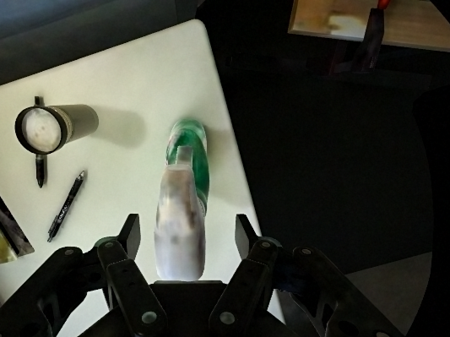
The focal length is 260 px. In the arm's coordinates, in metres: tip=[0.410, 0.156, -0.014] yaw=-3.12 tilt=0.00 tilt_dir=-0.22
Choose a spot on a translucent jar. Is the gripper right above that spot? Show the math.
Translucent jar: at (78, 127)
Spot straight below the gripper: (188, 219)
Gap right in the picture ≈ -0.135 m
Gap up in the picture ≈ 0.052 m
Picture right, in the arm's axes = (cos(yaw), sin(yaw)) = (cos(-3.12), sin(-3.12)) = (-1.000, -0.022)
Picture up, in the arm's axes = (-sin(yaw), cos(yaw)) = (0.022, -1.000)
Move = gap right · picture right + gap up · picture up = -0.135 · (-1.000, -0.022) + 0.052 · (0.022, -1.000) = (0.136, -0.049) m
Target = tip + move = (0.410, 0.156) + (0.136, -0.049) = (0.546, 0.107) m
Distance to move = √(0.136² + (-0.049)²) = 0.145 m
Lined up (within 0.02 m)? 0.145 ≥ 0.02, so no
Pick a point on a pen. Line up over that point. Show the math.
Pen: at (40, 179)
Spot straight below the gripper: (188, 219)
Gap right in the picture ≈ -0.233 m
Gap up in the picture ≈ -0.037 m (measured in the arm's xy plane; from this camera angle, the point appears above the landing spot)
Picture right, in the arm's axes = (cos(yaw), sin(yaw)) = (cos(-3.12), sin(-3.12)) = (-1.000, -0.022)
Picture up, in the arm's axes = (-sin(yaw), cos(yaw)) = (0.022, -1.000)
Move = gap right · picture right + gap up · picture up = -0.233 · (-1.000, -0.022) + (-0.037) · (0.022, -1.000) = (0.232, 0.042) m
Target = tip + move = (0.410, 0.156) + (0.232, 0.042) = (0.642, 0.198) m
Distance to move = √(0.232² + 0.042²) = 0.236 m
Lined up before moving (within 0.02 m)? 0.236 ≥ 0.02, so no
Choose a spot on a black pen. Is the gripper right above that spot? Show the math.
Black pen: at (67, 202)
Spot straight below the gripper: (188, 219)
Gap right in the picture ≈ -0.194 m
Gap up in the picture ≈ -0.076 m (measured in the arm's xy plane; from this camera angle, the point appears above the landing spot)
Picture right, in the arm's axes = (cos(yaw), sin(yaw)) = (cos(-3.12), sin(-3.12)) = (-1.000, -0.022)
Picture up, in the arm's axes = (-sin(yaw), cos(yaw)) = (0.022, -1.000)
Move = gap right · picture right + gap up · picture up = -0.194 · (-1.000, -0.022) + (-0.076) · (0.022, -1.000) = (0.192, 0.080) m
Target = tip + move = (0.410, 0.156) + (0.192, 0.080) = (0.602, 0.236) m
Distance to move = √(0.192² + 0.080²) = 0.208 m
Lined up (within 0.02 m)? 0.208 ≥ 0.02, so no
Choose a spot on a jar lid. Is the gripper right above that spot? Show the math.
Jar lid: at (35, 134)
Spot straight below the gripper: (188, 219)
Gap right in the picture ≈ -0.168 m
Gap up in the picture ≈ 0.048 m
Picture right, in the arm's axes = (cos(yaw), sin(yaw)) = (cos(-3.12), sin(-3.12)) = (-1.000, -0.022)
Picture up, in the arm's axes = (-sin(yaw), cos(yaw)) = (0.022, -1.000)
Move = gap right · picture right + gap up · picture up = -0.168 · (-1.000, -0.022) + 0.048 · (0.022, -1.000) = (0.169, -0.044) m
Target = tip + move = (0.410, 0.156) + (0.169, -0.044) = (0.579, 0.112) m
Distance to move = √(0.169² + (-0.044)²) = 0.175 m
Lined up (within 0.02 m)? 0.175 ≥ 0.02, so no
